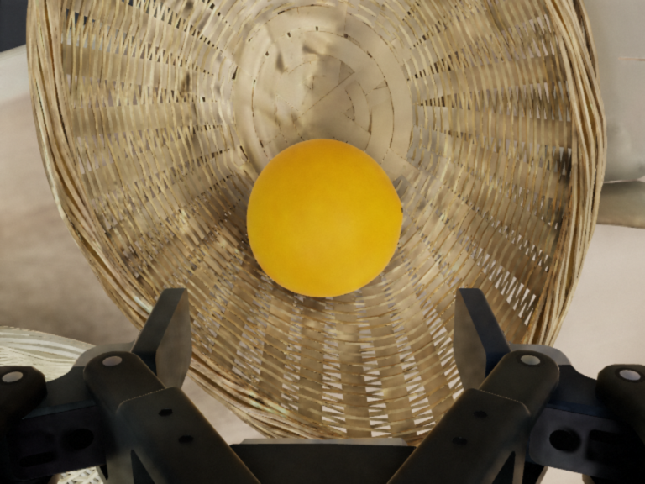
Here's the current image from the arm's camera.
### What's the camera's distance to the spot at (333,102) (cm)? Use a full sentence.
The spot at (333,102) sits 28.0 centimetres from the camera.

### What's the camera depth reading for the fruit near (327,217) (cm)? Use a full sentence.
The scene depth at the fruit near (327,217) is 24.2 centimetres.

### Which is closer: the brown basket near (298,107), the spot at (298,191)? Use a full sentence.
Checking the brown basket near (298,107) against the spot at (298,191), the one with less depth is the spot at (298,191).

